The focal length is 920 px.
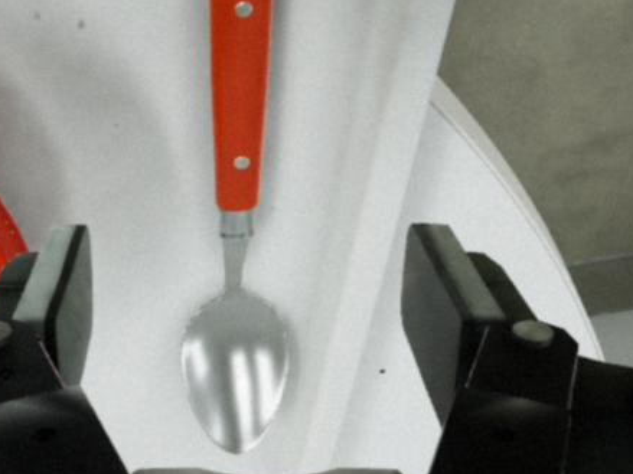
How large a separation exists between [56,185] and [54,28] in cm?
5.8

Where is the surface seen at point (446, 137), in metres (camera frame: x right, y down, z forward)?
(0.041, -0.032, 0.298)

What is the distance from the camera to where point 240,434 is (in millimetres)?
346

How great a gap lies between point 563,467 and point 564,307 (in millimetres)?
266

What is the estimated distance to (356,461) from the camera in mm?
408

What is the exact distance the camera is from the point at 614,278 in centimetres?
131.5

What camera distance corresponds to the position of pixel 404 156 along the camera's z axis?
0.269m

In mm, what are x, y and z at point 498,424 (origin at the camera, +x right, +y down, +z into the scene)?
(19, 19, 102)

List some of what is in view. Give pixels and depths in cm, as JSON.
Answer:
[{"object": "red handled utensil", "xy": [231, 333], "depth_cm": 33.9}]

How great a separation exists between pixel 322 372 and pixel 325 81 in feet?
0.365

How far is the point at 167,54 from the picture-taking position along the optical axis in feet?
0.861

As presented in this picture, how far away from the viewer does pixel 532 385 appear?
0.387 feet

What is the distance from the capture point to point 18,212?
0.297 meters

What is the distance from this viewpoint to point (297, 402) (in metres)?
0.356
